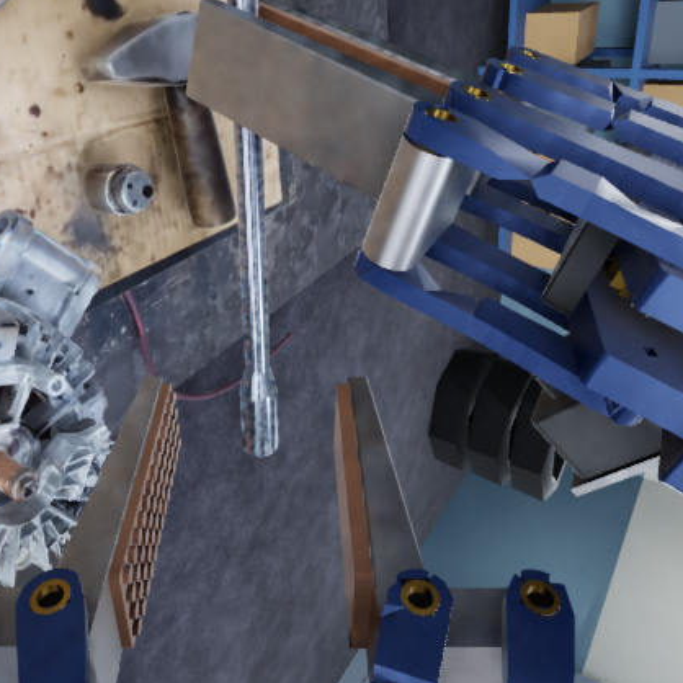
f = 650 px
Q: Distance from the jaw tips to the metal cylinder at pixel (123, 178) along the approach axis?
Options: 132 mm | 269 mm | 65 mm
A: 269 mm
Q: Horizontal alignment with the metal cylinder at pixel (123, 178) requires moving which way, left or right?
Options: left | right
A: left
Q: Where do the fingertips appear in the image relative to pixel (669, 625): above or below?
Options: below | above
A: above
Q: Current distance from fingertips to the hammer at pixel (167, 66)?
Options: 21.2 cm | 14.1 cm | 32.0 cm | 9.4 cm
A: 32.0 cm
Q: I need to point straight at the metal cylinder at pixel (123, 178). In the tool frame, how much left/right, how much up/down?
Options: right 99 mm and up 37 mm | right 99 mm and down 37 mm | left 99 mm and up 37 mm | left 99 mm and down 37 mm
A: left 99 mm and down 37 mm
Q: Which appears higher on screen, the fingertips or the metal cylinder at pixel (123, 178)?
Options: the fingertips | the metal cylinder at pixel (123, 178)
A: the metal cylinder at pixel (123, 178)
